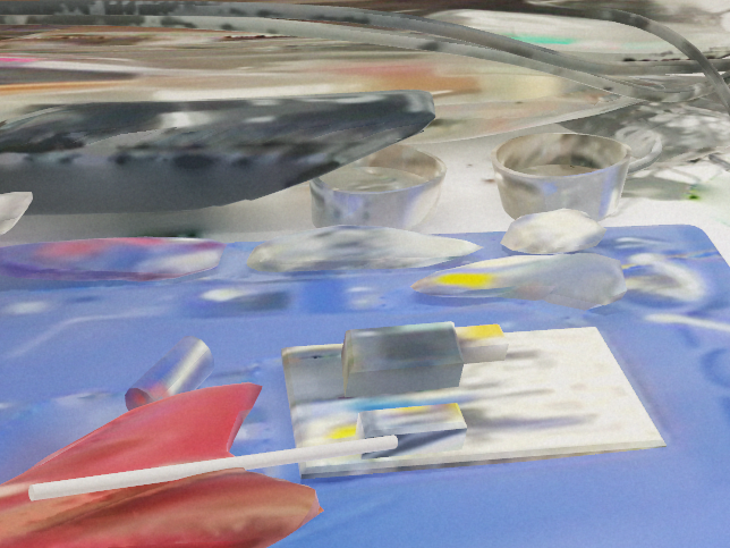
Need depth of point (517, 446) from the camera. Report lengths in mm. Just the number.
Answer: 527
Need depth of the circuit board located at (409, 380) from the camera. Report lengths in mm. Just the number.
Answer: 559
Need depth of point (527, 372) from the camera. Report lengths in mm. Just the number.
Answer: 576
